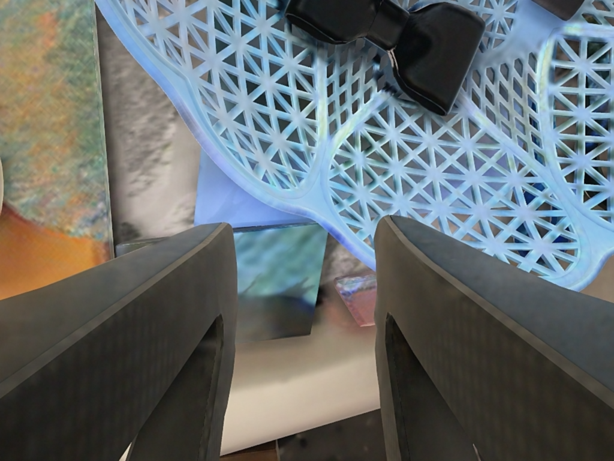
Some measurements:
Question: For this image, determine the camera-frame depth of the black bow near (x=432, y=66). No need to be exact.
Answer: Roughly 16 centimetres

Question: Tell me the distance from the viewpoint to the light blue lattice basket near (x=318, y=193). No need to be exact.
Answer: Roughly 14 centimetres

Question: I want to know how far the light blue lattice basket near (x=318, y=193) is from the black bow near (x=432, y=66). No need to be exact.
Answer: Roughly 6 centimetres

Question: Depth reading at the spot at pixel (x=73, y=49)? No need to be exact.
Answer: Roughly 17 centimetres

